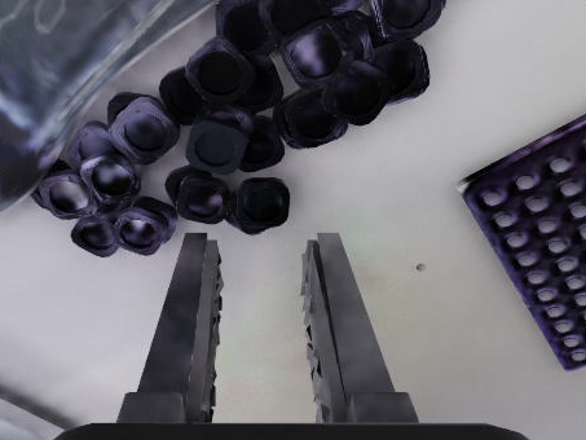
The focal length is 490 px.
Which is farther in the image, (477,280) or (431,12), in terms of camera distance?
(477,280)

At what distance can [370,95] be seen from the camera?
94 mm

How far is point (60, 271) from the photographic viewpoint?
12.3cm

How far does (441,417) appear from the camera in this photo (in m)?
0.169

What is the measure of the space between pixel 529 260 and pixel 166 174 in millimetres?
90

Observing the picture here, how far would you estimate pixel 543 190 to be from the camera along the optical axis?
0.114 m

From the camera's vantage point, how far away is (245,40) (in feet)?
0.298

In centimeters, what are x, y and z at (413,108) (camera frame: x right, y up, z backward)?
(2.5, 2.3, -10.3)

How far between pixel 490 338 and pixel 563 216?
4.5 centimetres

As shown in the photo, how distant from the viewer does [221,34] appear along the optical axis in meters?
0.088

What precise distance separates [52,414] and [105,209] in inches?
3.56

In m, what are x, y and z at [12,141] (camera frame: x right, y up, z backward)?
(-0.055, 0.015, -0.092)

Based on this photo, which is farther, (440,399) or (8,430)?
(440,399)

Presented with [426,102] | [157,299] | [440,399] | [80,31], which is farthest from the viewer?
[440,399]

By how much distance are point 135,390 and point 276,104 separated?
0.106 meters

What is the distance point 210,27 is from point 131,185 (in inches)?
1.45

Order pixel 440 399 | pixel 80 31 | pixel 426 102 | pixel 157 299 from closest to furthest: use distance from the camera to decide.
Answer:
pixel 80 31 → pixel 426 102 → pixel 157 299 → pixel 440 399

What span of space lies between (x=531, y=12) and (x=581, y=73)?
0.018 meters

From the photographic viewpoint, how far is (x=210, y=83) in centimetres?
9.3

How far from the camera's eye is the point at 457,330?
0.144 meters

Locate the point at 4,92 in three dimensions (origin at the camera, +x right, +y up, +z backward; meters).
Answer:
(-0.052, 0.023, -0.085)

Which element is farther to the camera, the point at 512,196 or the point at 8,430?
the point at 8,430

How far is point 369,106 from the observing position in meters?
0.095
